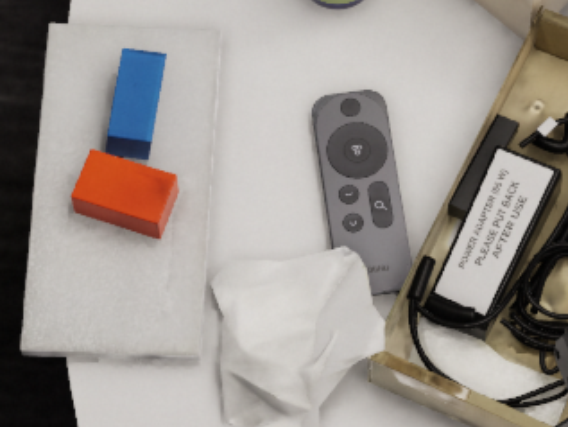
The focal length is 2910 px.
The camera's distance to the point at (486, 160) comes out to 1.84 m.
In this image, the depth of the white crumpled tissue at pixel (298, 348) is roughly 1.82 m.
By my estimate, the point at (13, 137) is 2.74 m from the camera.
